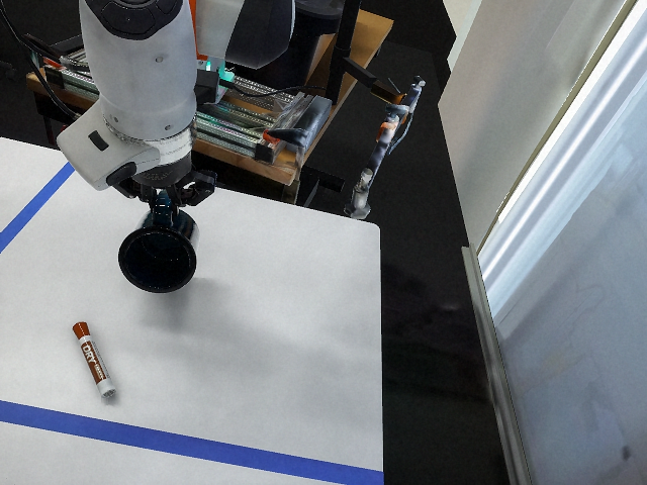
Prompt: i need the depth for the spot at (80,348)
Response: 24.6 in

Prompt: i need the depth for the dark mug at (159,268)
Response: 27.6 in

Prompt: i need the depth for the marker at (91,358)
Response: 23.6 in

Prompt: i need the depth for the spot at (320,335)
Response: 28.7 in

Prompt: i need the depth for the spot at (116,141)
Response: 17.2 in

